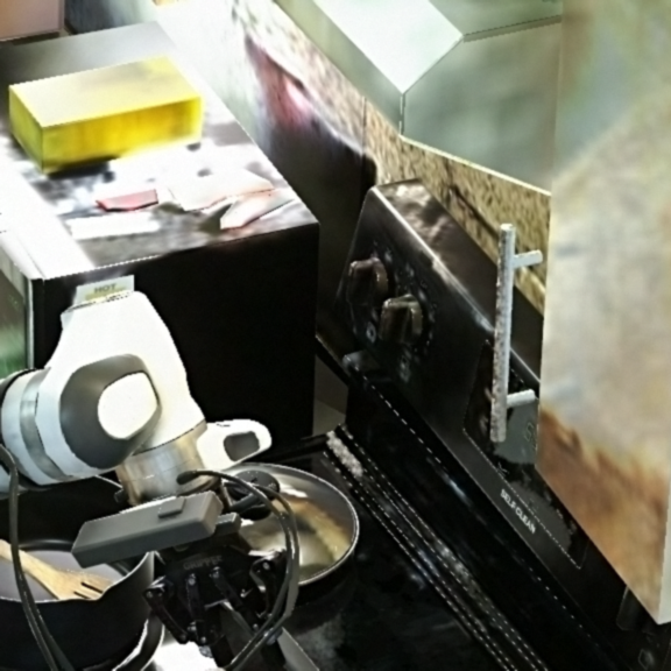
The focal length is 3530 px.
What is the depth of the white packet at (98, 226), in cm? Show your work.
Physical size ≈ 7.4 cm
Opposite edges: (71, 229), (146, 221)
Size in pixels = sqrt((146 - 71)^2 + (229 - 221)^2) = 75 px
Distance = focal length * physical size / size in pixels = 3530 * 7.4 / 75 = 348.3 cm
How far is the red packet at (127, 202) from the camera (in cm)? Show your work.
Physical size ≈ 5.7 cm
Opposite edges: (102, 207), (158, 197)
Size in pixels = sqrt((158 - 102)^2 + (207 - 197)^2) = 57 px
Distance = focal length * physical size / size in pixels = 3530 * 5.7 / 57 = 353.0 cm
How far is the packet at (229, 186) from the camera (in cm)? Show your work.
Physical size ≈ 9.7 cm
Opposite edges: (175, 199), (266, 179)
Size in pixels = sqrt((266 - 175)^2 + (199 - 179)^2) = 93 px
Distance = focal length * physical size / size in pixels = 3530 * 9.7 / 93 = 368.2 cm
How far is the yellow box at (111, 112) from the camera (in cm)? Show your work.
Physical size ≈ 19.3 cm
Opposite edges: (11, 133), (199, 95)
Size in pixels = sqrt((199 - 11)^2 + (133 - 95)^2) = 192 px
Distance = focal length * physical size / size in pixels = 3530 * 19.3 / 192 = 354.8 cm
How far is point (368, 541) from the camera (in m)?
3.426
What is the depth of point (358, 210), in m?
3.665
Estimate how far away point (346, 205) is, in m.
3.691
